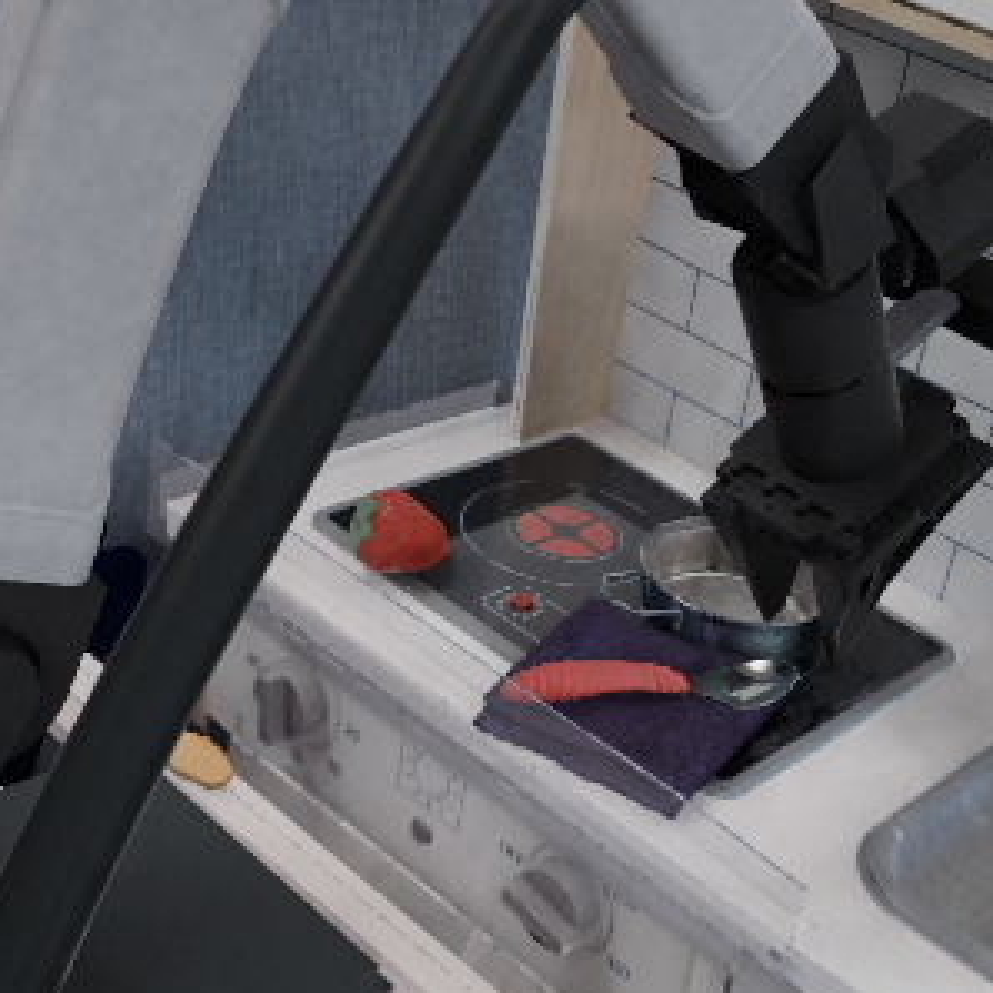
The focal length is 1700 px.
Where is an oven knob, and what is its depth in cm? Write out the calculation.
Pixel: (551, 894)
Edges: (526, 869), (589, 939)
Size in pixels = √((589 - 526)² + (939 - 869)²) = 94 px
Actual size ≈ 4.1 cm
Depth = focal length × actual size / size in pixels = 1700 × 4.1 / 94 = 74.1 cm
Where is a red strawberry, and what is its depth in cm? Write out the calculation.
Pixel: (398, 531)
Edges: (350, 531), (445, 531)
Size in pixels = 445 - 350 = 95 px
Actual size ≈ 4.4 cm
Depth = focal length × actual size / size in pixels = 1700 × 4.4 / 95 = 78.7 cm
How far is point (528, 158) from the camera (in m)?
1.043
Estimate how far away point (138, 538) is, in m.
0.945
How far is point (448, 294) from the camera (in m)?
1.045
